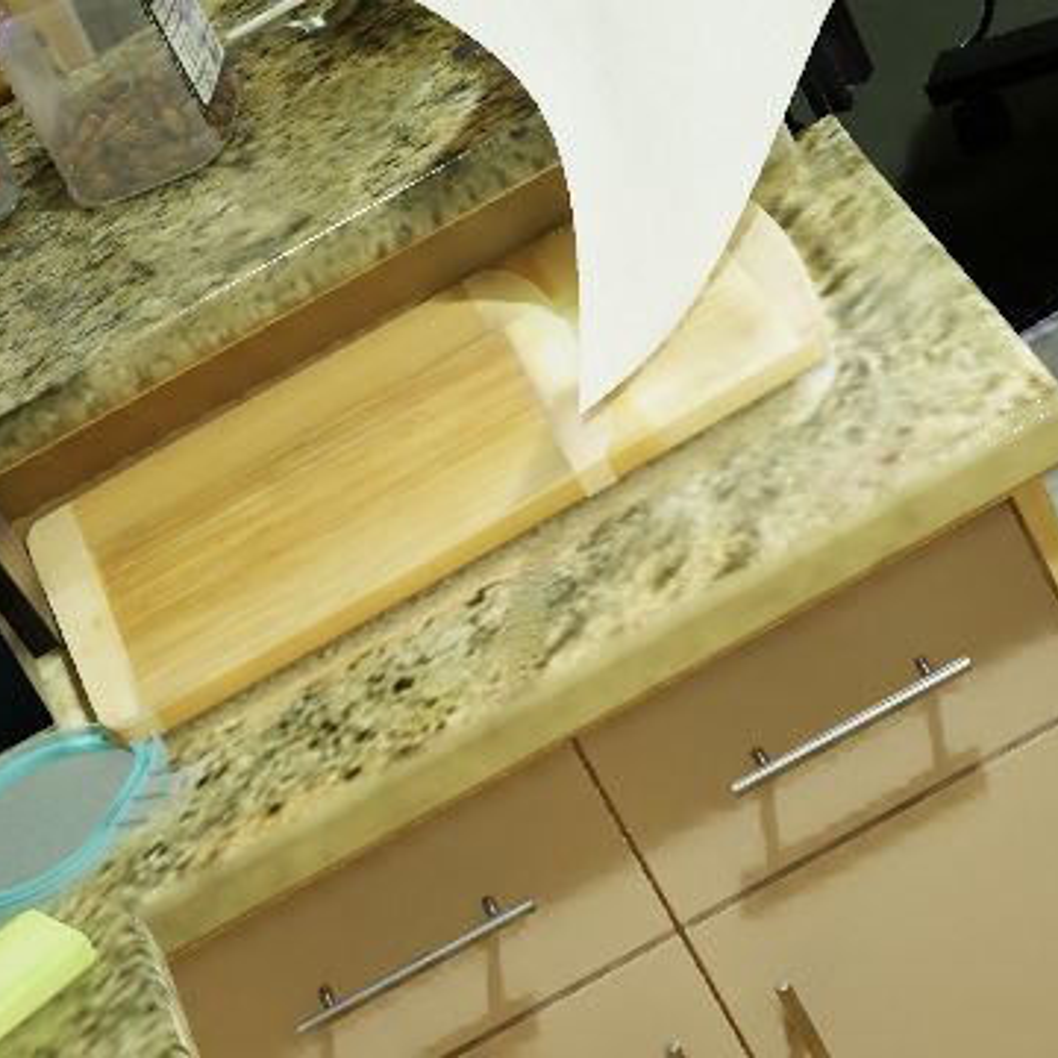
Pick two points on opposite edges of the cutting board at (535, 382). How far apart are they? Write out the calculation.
Real size ≈ 49.2 cm
Opposite edges: (67, 645), (789, 241)
Apparent size = √((789 − 67)² + (645 − 241)²) = 827 px
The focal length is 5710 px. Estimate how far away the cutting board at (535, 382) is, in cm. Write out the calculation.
Distance = focal length × real size ÷ apparent size = 5710 × 49.2 ÷ 827 = 339.7 cm
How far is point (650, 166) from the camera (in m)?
3.37
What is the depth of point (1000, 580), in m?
3.21
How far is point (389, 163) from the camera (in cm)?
354.9
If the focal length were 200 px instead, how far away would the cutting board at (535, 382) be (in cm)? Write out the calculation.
Distance = focal length × real size ÷ apparent size = 200 × 49.2 ÷ 827 = 11.9 cm
